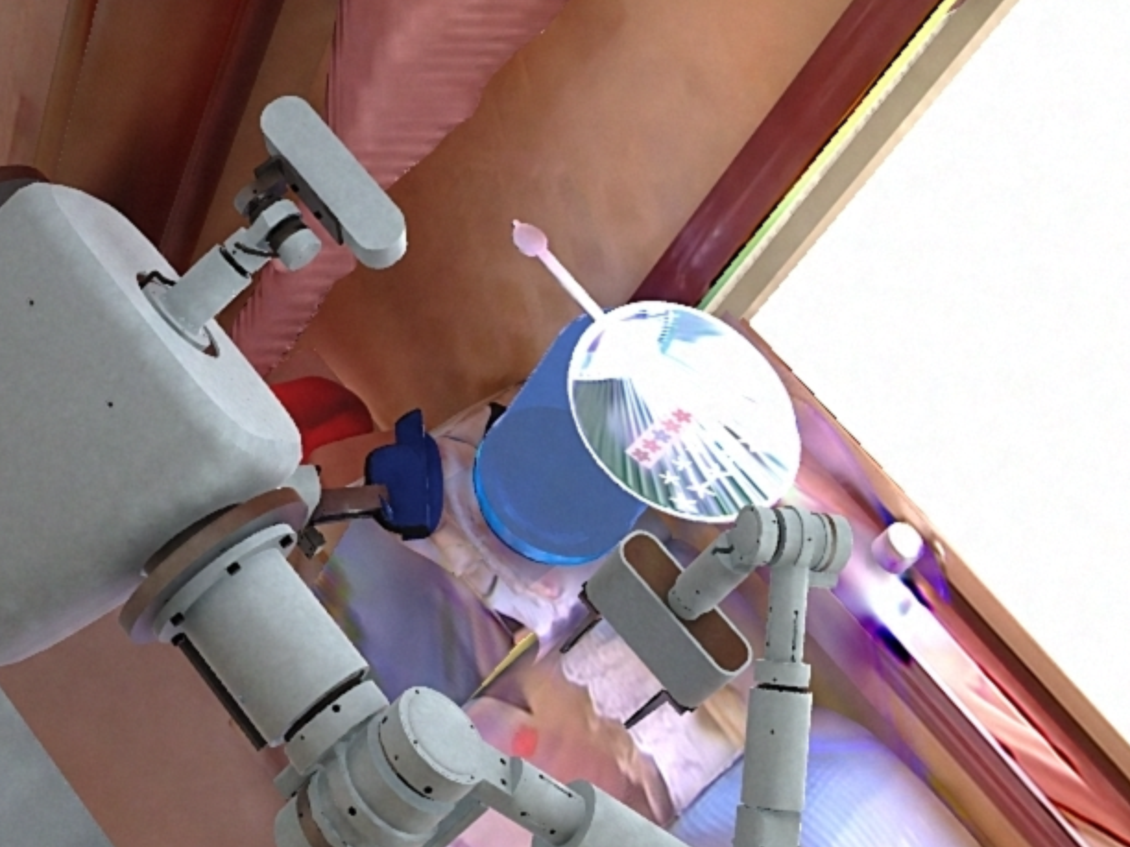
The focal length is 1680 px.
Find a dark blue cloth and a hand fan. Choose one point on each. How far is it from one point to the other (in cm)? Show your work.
Dark blue cloth: pixel (412, 453), depth ≈ 197.3 cm
Hand fan: pixel (660, 421), depth ≈ 178.8 cm
Difference in the image plane ≈ 27.9 cm
Depth difference = 197.3 - 178.8 = 18.5 cm
Total distance = √(difference in the image plane² + depth difference²) = √(27.9² + 18.5²) = 33.5 cm
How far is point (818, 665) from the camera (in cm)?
201.6
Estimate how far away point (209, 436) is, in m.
1.223
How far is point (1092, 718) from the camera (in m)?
1.875
